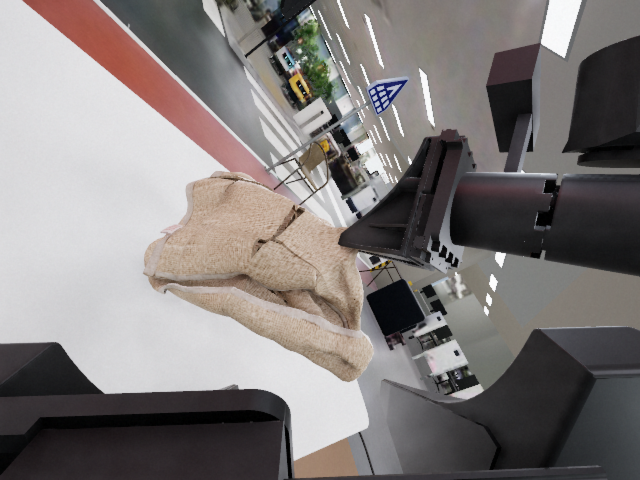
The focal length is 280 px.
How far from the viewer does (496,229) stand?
0.182 meters

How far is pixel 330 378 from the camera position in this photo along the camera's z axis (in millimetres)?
634

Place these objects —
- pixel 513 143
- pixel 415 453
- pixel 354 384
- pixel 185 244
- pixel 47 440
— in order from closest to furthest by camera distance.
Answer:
1. pixel 47 440
2. pixel 415 453
3. pixel 513 143
4. pixel 185 244
5. pixel 354 384

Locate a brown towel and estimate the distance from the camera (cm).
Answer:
(220, 260), 26.5 cm

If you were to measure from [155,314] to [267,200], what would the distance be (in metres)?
0.194

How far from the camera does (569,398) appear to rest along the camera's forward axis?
0.143 feet

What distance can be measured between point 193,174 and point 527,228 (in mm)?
542

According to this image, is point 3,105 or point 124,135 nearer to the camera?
point 3,105

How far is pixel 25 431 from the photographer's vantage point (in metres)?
0.032

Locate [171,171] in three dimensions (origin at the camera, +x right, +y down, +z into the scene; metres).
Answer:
(-0.260, -0.120, 0.487)

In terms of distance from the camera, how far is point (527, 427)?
0.052 m

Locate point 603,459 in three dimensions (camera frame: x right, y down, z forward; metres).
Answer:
(0.049, 0.038, 0.048)

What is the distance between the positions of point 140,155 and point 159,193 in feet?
0.224

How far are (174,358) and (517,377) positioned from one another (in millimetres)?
356

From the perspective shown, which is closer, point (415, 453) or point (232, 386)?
point (415, 453)

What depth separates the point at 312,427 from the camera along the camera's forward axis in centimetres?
48.8

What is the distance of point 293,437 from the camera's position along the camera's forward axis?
17.07 inches

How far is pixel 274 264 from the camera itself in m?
0.251
